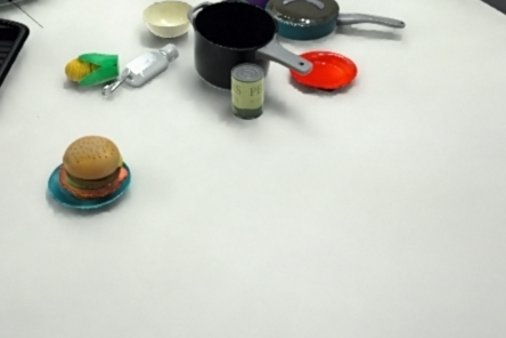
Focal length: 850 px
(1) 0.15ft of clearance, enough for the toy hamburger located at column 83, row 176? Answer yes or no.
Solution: no
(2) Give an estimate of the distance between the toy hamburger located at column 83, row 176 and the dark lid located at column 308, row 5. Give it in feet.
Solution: They're about 1.6ft apart.
